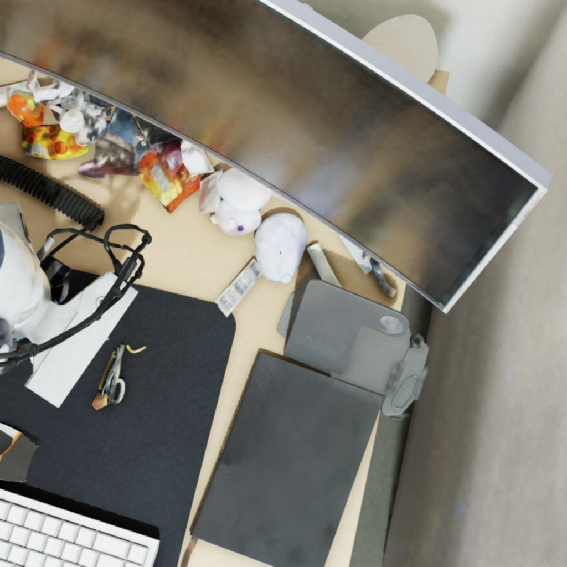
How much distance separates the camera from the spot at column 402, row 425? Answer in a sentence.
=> Along the camera's viewing axis, the spot at column 402, row 425 is 6.5 ft out.
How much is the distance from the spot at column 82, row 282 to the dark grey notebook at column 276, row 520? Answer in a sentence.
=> Measured in 3D, the distance from the spot at column 82, row 282 to the dark grey notebook at column 276, row 520 is 1.1 ft.
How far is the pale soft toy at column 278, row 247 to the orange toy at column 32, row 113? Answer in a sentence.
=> The Euclidean distance from the pale soft toy at column 278, row 247 to the orange toy at column 32, row 113 measures 1.1 ft.
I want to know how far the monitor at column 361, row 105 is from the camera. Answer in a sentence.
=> The monitor at column 361, row 105 sits 2.8 ft from the camera.
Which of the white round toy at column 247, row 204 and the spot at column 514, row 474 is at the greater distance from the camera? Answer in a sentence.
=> For the white round toy at column 247, row 204 versus the spot at column 514, row 474, the deeper object is the white round toy at column 247, row 204.
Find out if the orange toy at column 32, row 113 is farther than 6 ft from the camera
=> No
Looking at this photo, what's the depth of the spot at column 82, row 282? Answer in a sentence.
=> The distance from the camera to the spot at column 82, row 282 is 4.2 ft.
